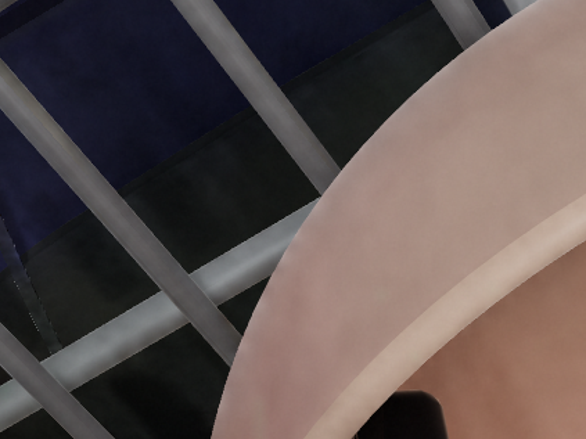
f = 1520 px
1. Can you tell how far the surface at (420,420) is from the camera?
Roughly 4.3 inches from the viewpoint.
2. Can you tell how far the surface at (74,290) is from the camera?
Roughly 23.7 inches from the viewpoint.
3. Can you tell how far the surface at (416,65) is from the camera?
Roughly 21.9 inches from the viewpoint.
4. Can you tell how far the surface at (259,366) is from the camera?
Roughly 4.5 inches from the viewpoint.
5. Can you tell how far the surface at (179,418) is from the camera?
Roughly 25.5 inches from the viewpoint.
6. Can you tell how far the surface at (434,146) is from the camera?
Roughly 4.2 inches from the viewpoint.
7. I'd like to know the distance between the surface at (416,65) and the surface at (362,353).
About 18.3 inches, straight-line.
